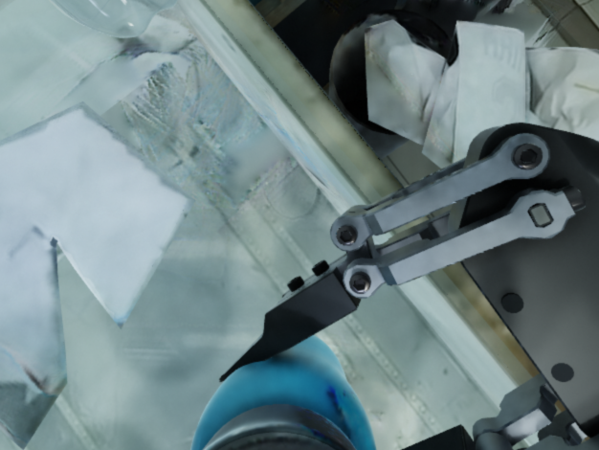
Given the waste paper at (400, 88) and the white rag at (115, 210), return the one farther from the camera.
I'd go with the waste paper.

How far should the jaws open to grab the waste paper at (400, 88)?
4.1 inches wide.

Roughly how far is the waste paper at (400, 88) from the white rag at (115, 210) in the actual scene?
Just about 17.3 inches.

